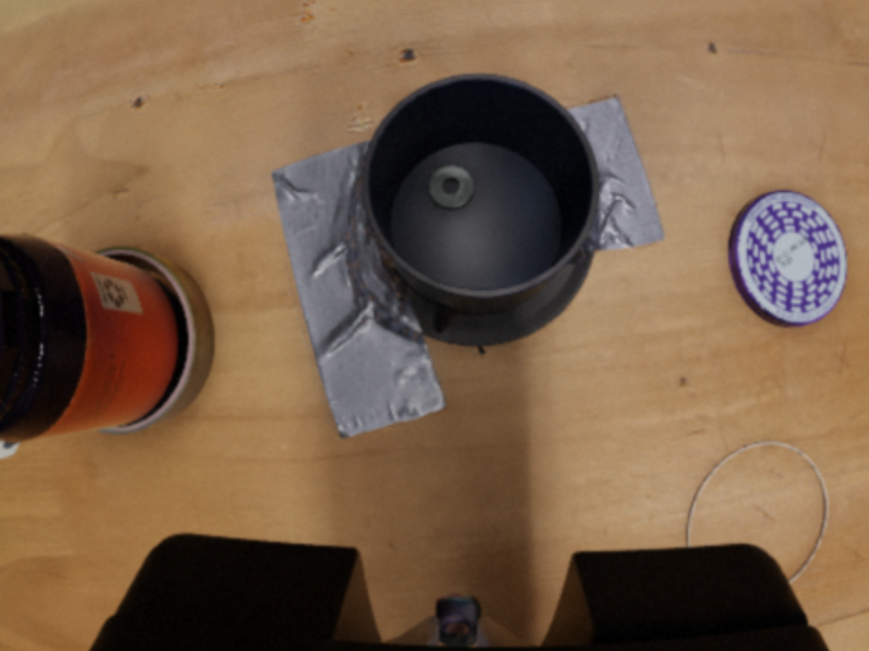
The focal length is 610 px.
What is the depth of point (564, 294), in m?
0.259
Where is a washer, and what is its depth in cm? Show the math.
Location: (459, 172)
Edges: (427, 187), (475, 187)
Apparent size = 475 - 427 = 48 px
Physical size: about 2.0 cm
Distance from the camera = focal length * physical size / apparent size = 610 * 2.0 / 48 = 25.4 cm
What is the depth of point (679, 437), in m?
0.263
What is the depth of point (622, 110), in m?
0.264
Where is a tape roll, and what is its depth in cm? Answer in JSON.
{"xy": [200, 315], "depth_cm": 24.9}
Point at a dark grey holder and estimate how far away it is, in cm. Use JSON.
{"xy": [489, 278], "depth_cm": 26.0}
